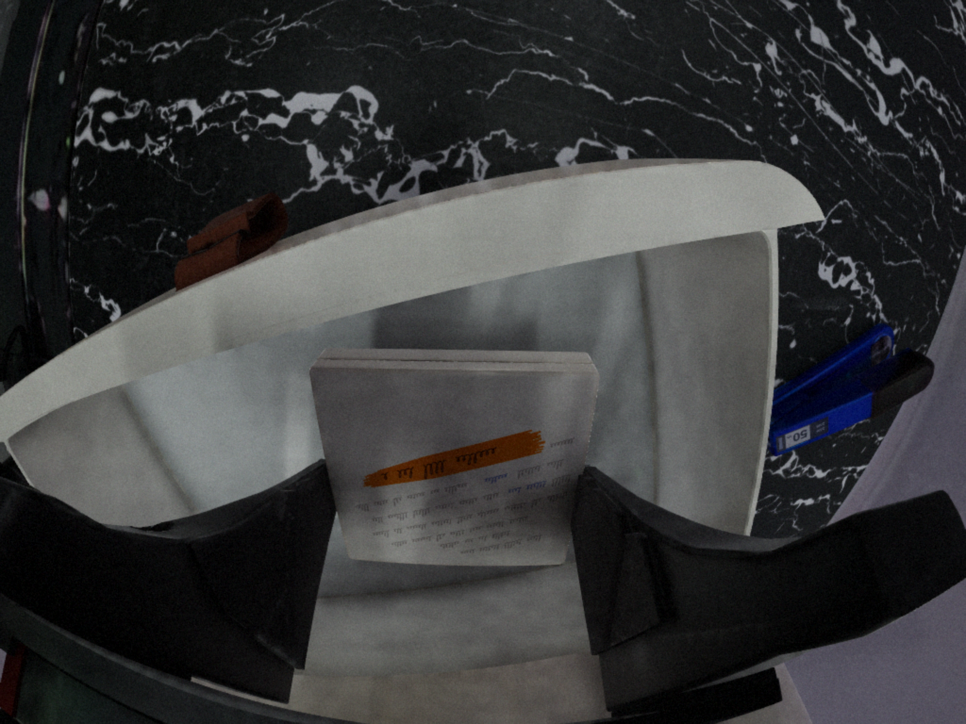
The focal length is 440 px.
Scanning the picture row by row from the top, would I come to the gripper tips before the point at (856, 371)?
No.
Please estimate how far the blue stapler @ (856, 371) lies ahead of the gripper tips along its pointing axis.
About 10.0 cm.
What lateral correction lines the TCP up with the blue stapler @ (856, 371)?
Right by 29.4 cm.
